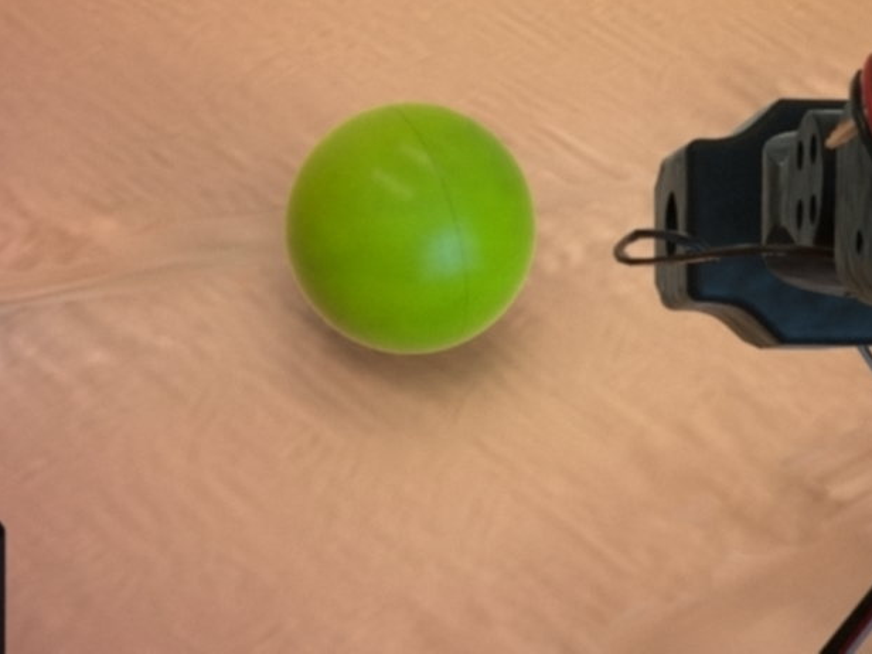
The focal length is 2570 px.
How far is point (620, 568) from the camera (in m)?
0.591
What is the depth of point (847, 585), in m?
0.593
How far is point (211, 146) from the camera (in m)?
0.703
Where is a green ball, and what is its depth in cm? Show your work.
Position in the image: (421, 208)
Edges: (320, 138), (498, 317)
Apparent span = sqrt((498 - 320)^2 + (317 - 138)^2) = 252 px
Actual span: about 6.1 cm
Depth = focal length * actual span / apparent span = 2570 * 6.1 / 252 = 62.2 cm
